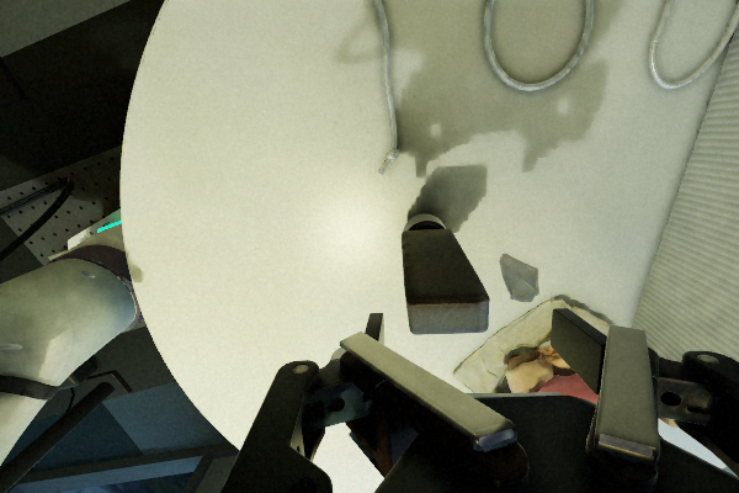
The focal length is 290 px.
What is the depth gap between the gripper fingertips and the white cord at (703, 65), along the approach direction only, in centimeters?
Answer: 13.0 centimeters
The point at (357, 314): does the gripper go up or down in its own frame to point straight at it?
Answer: Down
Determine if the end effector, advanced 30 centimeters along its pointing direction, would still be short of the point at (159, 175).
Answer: No
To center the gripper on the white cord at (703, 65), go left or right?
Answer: Right
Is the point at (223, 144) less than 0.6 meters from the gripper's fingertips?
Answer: Yes
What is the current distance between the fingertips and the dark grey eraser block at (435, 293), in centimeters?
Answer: 1.9 centimeters
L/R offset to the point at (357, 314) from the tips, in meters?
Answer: 0.084 meters left
